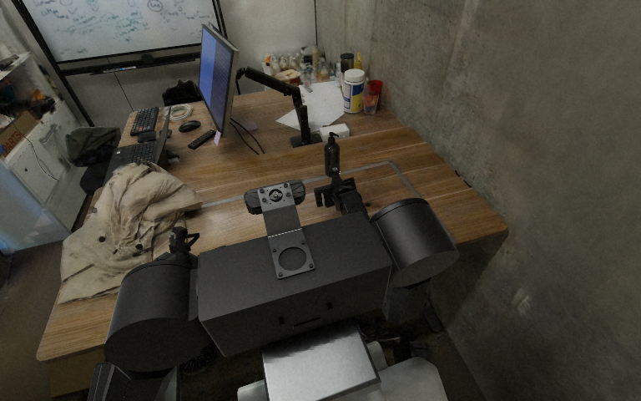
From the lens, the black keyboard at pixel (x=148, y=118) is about 1.79 m away.
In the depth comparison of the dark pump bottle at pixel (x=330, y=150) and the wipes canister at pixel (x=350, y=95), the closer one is the dark pump bottle.
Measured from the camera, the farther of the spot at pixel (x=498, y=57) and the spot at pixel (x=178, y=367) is the spot at pixel (x=178, y=367).
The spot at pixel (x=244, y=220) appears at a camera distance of 1.16 m.
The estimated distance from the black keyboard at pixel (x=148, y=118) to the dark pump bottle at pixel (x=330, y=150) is 1.20 m.
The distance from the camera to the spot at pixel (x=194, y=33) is 2.35 m.
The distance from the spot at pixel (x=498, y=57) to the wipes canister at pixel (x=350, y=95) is 0.83 m.
